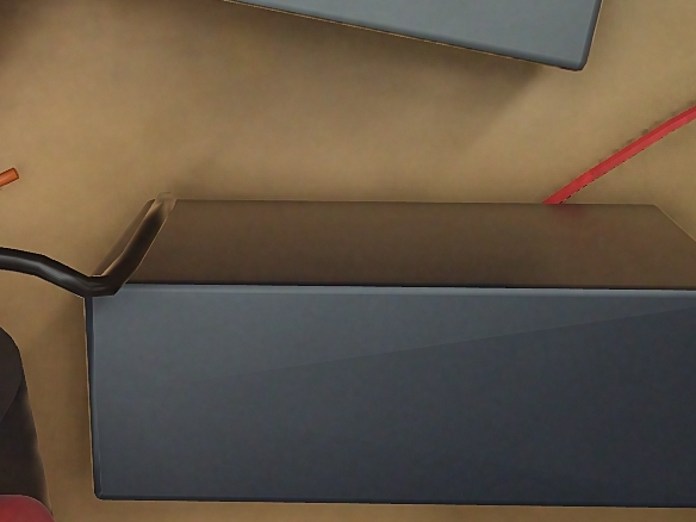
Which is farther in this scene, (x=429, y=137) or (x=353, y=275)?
(x=429, y=137)

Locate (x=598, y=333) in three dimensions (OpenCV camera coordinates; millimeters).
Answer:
(18, 5, 86)

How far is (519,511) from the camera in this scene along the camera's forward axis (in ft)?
0.391

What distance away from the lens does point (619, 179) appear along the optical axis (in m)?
0.113

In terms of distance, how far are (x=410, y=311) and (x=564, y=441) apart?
0.049 feet

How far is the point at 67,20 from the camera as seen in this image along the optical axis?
110mm

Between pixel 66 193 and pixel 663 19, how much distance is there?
5.7 centimetres

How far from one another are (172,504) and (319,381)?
0.129ft

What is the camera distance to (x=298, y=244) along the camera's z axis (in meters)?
0.096

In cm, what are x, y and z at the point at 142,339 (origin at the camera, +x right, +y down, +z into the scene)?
(-1.5, 0.6, 8.6)

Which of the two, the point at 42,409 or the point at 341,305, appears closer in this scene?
the point at 341,305

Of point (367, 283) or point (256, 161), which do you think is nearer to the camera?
point (367, 283)

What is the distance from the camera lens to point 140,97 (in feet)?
0.366

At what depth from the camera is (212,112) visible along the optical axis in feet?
0.366

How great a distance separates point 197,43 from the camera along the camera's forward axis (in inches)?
4.35

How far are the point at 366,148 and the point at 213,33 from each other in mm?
17

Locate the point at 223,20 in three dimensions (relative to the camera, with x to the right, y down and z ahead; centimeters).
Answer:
(-1.1, -2.2, 11.0)

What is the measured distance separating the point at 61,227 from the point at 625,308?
5.5 centimetres

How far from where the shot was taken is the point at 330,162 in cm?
11.3

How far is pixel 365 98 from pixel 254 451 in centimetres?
3.8

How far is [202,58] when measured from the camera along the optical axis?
4.36 inches
